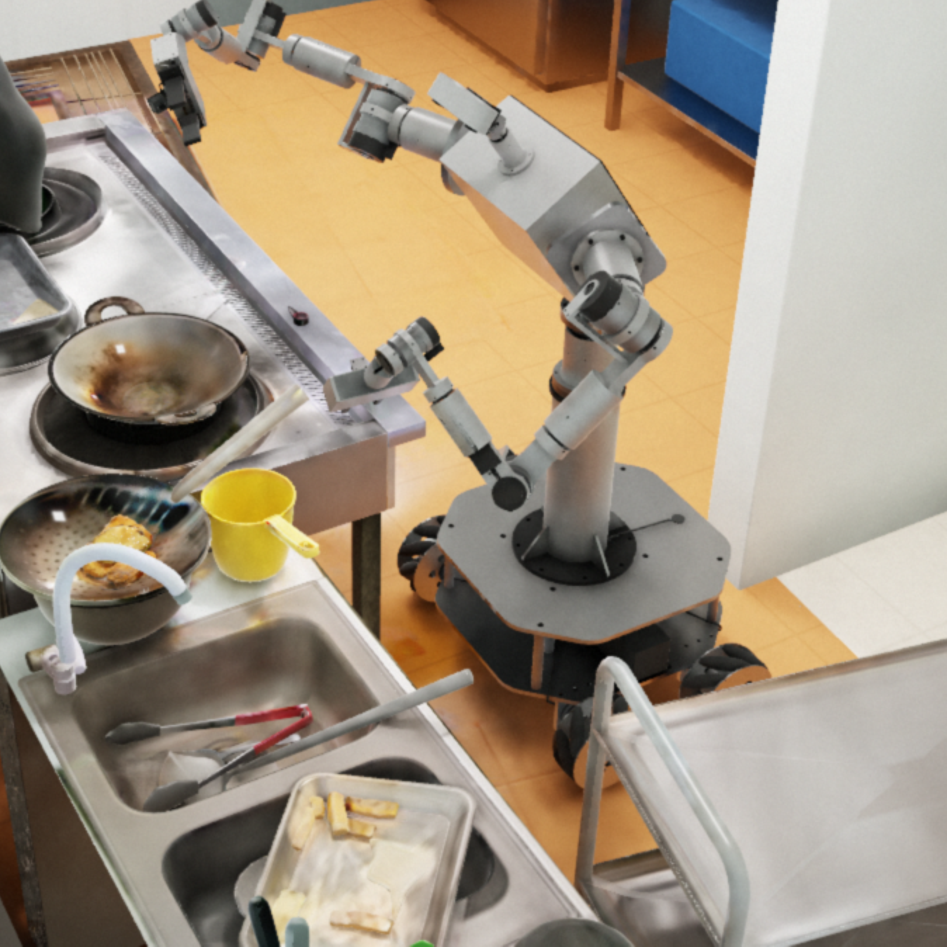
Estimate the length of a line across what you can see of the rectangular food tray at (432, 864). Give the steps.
Actual span ≈ 25.7 cm
Opposite edges: (268, 854), (460, 875)
Span in the image = √((460 − 268)² + (875 − 854)²) = 193 px
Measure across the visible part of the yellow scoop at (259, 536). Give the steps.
Actual span ≈ 18.0 cm
Opposite edges: (232, 470), (275, 574)
Span in the image = √((275 − 232)² + (574 − 470)²) = 113 px
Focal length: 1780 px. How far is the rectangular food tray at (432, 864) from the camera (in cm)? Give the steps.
Depth = focal length × actual span ÷ span in the image = 1780 × 25.7 ÷ 193 = 237.0 cm
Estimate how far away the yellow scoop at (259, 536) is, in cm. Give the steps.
Depth = focal length × actual span ÷ span in the image = 1780 × 18.0 ÷ 113 = 283.5 cm
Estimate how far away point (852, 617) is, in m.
3.90
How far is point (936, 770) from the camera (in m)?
2.49
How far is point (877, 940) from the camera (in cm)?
262.7
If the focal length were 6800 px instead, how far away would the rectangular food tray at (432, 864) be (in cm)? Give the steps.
Depth = focal length × actual span ÷ span in the image = 6800 × 25.7 ÷ 193 = 905.5 cm
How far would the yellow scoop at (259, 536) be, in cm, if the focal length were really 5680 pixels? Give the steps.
Depth = focal length × actual span ÷ span in the image = 5680 × 18.0 ÷ 113 = 904.8 cm
